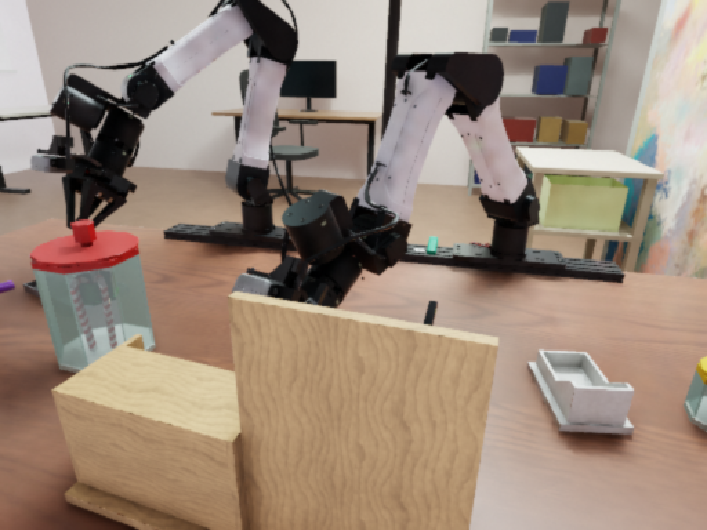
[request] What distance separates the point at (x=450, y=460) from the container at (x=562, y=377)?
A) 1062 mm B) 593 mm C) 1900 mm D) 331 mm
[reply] D
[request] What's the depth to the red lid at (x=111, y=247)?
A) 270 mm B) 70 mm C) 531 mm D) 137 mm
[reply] C
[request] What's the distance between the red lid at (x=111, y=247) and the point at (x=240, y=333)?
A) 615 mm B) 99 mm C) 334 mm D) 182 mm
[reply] C
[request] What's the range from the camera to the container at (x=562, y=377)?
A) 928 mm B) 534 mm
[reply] B
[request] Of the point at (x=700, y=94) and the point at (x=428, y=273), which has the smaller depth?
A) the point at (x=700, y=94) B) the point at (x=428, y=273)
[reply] B
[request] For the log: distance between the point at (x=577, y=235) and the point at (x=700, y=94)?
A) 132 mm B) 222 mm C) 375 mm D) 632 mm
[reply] D
